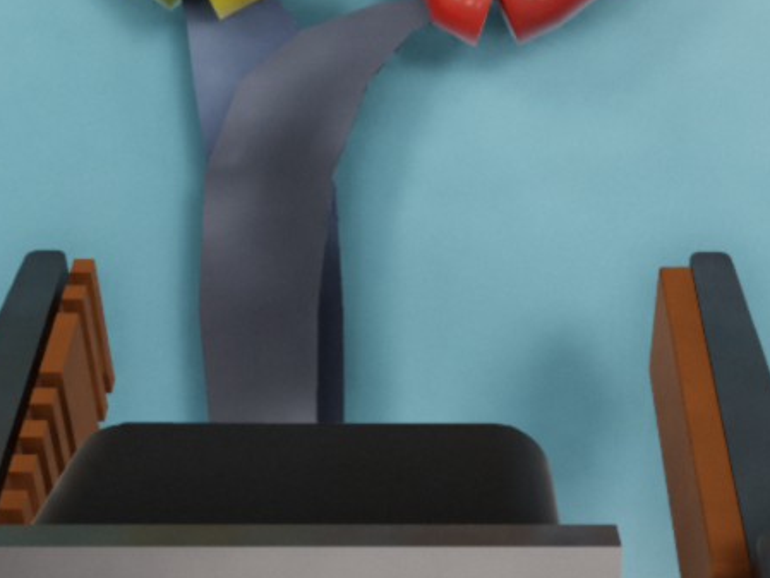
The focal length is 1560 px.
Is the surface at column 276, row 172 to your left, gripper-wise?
yes
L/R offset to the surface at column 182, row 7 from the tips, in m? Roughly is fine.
left 0.02 meters
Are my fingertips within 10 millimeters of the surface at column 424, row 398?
no
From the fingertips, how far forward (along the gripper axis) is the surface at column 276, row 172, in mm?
19 millimeters
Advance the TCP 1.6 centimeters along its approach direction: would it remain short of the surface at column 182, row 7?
yes
